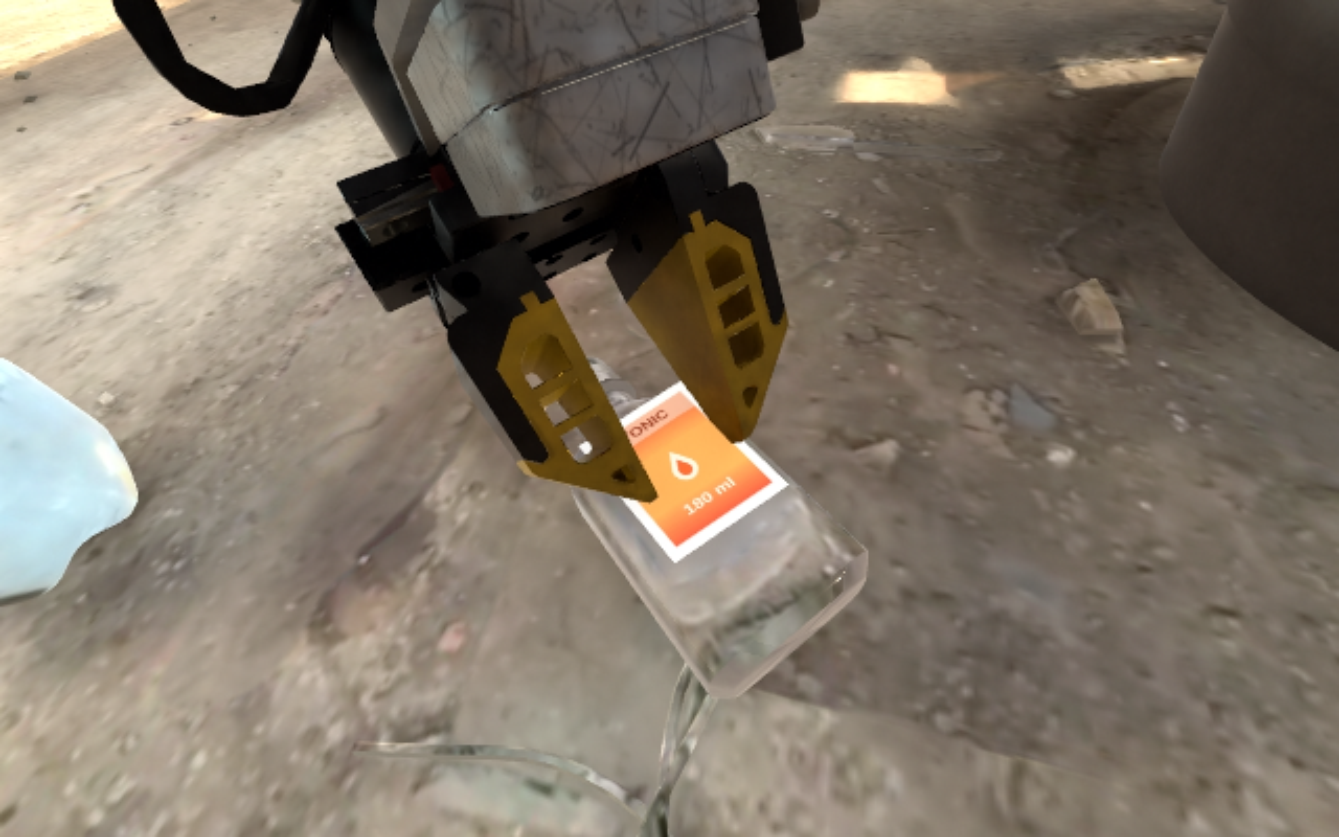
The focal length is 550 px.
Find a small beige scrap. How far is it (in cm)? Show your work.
Pixel: (1095, 319)
Edges: (1074, 286), (1103, 334)
Apparent span = √((1103 - 1074)² + (334 - 286)²) = 56 px
True span ≈ 2.3 cm
Depth = focal length × true span / apparent span = 550 × 2.3 / 56 = 22.6 cm
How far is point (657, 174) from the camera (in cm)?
13.3
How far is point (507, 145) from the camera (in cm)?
6.5
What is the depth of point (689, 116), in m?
0.071
